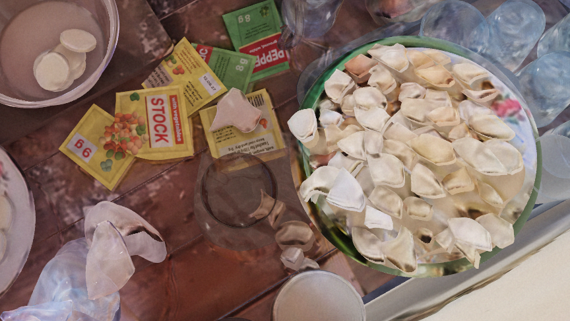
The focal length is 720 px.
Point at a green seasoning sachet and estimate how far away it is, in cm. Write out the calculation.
Pixel: (252, 32)
Edges: (247, 6), (270, 74)
Apparent size = √((270 - 247)² + (74 - 6)²) = 72 px
Actual size ≈ 9.2 cm
Distance = focal length · actual size / apparent size = 720 · 9.2 / 72 = 92.0 cm
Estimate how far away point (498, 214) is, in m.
0.697
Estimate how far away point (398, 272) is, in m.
0.693
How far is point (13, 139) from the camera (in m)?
0.836
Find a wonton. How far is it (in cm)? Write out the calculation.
Pixel: (350, 187)
Edges: (333, 183), (364, 198)
Apparent size = √((364 - 333)² + (198 - 183)²) = 34 px
Actual size ≈ 3.2 cm
Distance = focal length · actual size / apparent size = 720 · 3.2 / 34 = 67.8 cm
